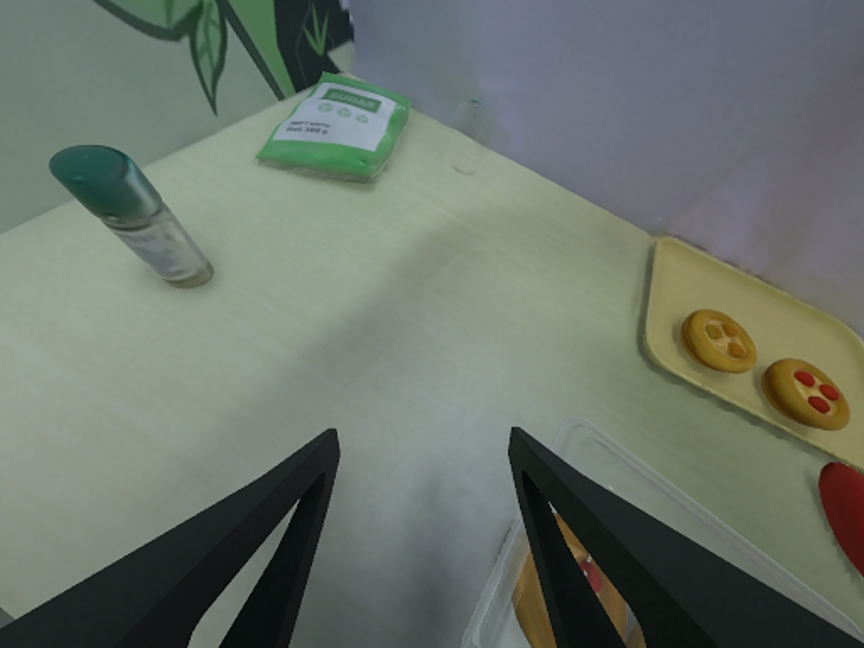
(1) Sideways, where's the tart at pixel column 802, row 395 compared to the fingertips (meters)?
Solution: Right 0.374 m
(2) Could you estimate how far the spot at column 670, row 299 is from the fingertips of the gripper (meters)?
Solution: 0.376 m
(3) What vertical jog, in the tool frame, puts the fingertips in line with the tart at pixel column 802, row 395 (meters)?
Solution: Down 0.082 m
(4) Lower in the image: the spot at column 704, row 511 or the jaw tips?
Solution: The spot at column 704, row 511
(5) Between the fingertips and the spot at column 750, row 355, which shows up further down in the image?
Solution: The fingertips
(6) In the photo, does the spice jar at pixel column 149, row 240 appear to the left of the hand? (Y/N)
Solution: Y
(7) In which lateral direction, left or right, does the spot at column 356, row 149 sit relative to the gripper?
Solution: Left
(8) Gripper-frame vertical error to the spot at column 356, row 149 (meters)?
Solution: Up 0.160 m
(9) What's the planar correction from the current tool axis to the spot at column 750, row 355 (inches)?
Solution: Right 13.1 in, down 1.9 in
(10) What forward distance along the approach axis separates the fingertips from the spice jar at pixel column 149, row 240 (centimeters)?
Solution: 11.1 cm
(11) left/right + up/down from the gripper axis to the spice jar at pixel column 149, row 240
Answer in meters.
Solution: Left 0.188 m, up 0.068 m
